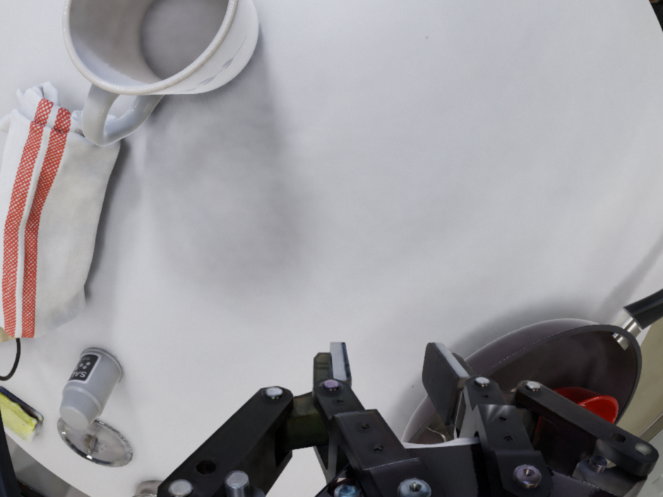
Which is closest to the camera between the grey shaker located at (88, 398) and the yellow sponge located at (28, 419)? the grey shaker
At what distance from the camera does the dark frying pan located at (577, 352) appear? 13.8in
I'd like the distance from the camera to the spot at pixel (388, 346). 12.5in
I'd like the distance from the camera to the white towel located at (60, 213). 7.6in
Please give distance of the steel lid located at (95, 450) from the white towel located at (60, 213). 12.6in
